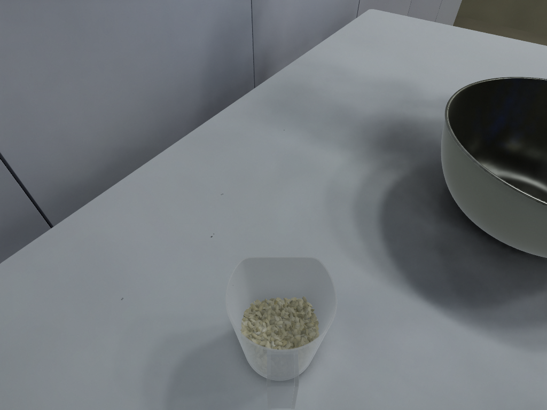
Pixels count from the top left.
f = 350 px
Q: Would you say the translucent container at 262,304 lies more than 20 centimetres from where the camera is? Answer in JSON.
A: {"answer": true}
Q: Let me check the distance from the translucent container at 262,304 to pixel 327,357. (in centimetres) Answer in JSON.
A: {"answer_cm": 6.4}
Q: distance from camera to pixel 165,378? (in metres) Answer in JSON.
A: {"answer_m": 0.253}
